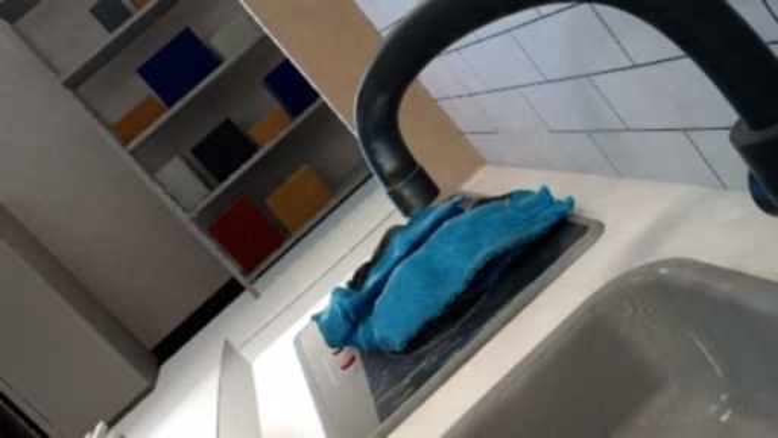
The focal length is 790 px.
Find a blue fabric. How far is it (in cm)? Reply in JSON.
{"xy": [467, 245], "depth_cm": 46.8}
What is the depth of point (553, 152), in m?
0.54
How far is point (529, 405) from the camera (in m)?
0.35
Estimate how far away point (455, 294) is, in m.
0.46
